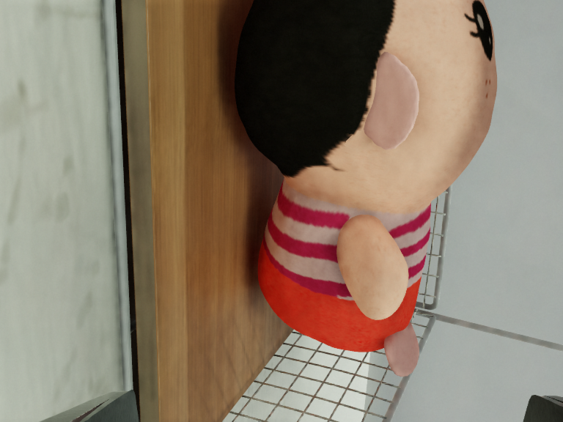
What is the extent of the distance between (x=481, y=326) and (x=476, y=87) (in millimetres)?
216

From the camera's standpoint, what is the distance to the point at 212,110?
23.9cm

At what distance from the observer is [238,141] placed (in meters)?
0.26

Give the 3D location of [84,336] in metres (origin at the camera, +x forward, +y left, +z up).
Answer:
(0.219, 0.064, -0.041)

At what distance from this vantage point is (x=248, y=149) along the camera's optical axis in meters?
0.27

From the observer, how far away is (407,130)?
20.4 cm

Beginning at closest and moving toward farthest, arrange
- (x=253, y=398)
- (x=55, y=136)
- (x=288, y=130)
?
(x=55, y=136)
(x=288, y=130)
(x=253, y=398)

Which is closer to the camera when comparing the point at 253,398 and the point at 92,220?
the point at 92,220

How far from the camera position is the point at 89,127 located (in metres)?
0.20

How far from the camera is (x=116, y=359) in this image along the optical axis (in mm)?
239

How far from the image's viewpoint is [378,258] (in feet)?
0.79

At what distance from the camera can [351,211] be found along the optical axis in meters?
0.25

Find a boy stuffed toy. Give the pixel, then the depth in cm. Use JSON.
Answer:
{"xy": [350, 124], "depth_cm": 21.5}

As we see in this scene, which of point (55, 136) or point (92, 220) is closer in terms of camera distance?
point (55, 136)

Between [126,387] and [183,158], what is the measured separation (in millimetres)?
87

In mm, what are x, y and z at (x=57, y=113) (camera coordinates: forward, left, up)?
(187, 63, 27)

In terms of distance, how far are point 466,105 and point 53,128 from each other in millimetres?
127

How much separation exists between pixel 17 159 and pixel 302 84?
8.9cm
